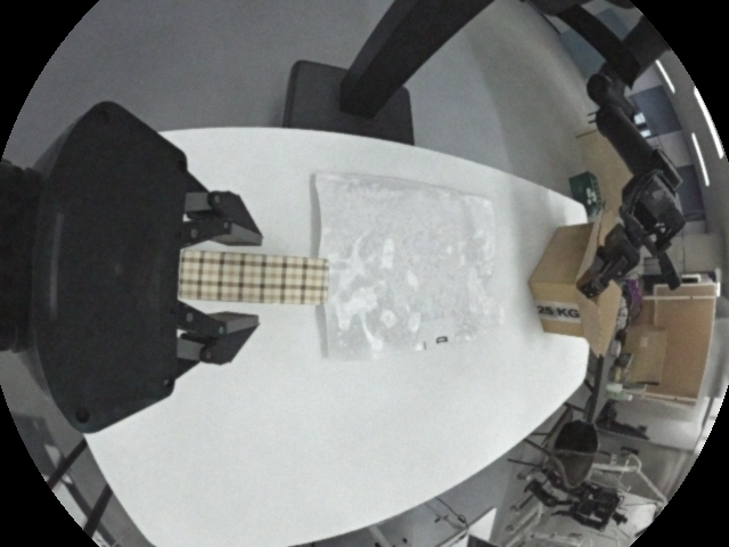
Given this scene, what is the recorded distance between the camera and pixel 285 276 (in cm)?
16.4

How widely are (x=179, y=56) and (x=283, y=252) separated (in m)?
1.52

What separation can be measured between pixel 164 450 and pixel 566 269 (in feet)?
2.17

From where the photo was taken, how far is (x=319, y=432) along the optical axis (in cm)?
27.1

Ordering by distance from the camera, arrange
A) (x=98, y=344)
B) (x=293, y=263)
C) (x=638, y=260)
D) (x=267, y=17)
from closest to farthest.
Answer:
(x=98, y=344), (x=293, y=263), (x=638, y=260), (x=267, y=17)

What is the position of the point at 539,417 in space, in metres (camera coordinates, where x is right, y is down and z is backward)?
(0.437, 0.360, -0.484)

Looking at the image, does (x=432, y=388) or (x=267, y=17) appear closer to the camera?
(x=432, y=388)

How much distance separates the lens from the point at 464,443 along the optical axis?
1.213ft

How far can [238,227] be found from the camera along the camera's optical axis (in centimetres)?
12.6

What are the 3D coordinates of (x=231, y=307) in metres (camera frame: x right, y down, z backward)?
(-0.134, 0.034, -0.240)

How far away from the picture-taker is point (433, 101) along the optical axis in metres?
1.42

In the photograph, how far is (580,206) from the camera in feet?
1.97

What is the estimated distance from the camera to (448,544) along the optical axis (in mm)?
509

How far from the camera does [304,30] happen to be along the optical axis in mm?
1073

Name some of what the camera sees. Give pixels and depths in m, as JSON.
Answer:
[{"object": "clear bubble wrap", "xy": [414, 300], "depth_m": 0.304}, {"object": "beige plaid box", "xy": [263, 270], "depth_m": 0.158}]

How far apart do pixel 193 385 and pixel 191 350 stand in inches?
7.16

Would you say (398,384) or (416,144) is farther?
(416,144)

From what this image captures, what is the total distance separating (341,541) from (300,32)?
313.8 cm
